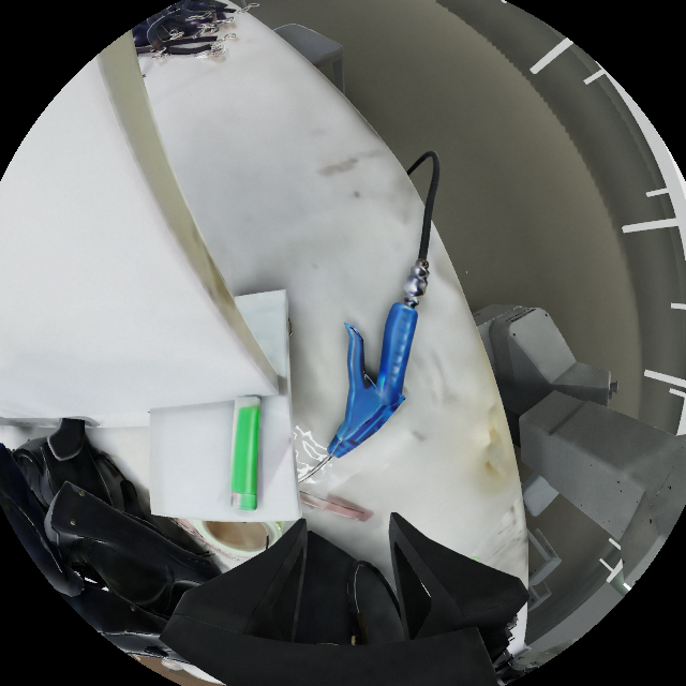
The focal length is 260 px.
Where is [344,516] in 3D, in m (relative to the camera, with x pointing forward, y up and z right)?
(0.300, -0.234, 0.002)

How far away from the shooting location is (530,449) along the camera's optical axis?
511 mm

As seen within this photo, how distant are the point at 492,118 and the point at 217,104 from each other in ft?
5.321

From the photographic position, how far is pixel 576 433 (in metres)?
0.368

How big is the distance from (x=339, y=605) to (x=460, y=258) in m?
1.197

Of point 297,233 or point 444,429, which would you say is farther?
point 444,429

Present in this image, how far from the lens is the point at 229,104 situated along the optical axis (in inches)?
8.44

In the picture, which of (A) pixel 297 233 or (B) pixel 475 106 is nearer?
(A) pixel 297 233

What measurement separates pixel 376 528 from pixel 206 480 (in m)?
0.275

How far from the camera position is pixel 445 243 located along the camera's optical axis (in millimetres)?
1016

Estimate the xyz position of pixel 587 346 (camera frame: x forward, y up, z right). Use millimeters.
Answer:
(1217, -25, 1658)

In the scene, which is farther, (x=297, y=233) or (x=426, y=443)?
(x=426, y=443)

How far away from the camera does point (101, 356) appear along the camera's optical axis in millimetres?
95

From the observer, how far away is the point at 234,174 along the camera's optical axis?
0.766 ft

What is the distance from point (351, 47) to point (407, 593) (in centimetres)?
193.7

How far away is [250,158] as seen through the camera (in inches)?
9.15

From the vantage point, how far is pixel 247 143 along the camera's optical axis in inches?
9.00
